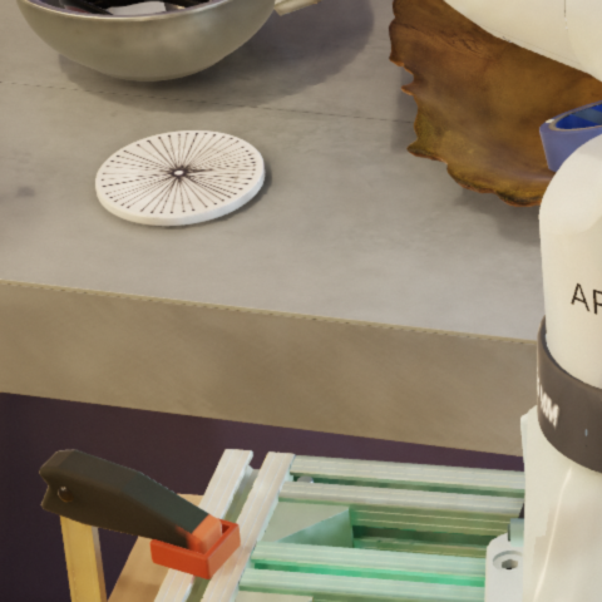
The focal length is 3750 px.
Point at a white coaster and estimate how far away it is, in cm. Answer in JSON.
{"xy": [182, 184], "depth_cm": 228.1}
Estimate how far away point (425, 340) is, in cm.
214.9
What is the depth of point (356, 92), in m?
2.380
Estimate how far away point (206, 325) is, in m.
2.192
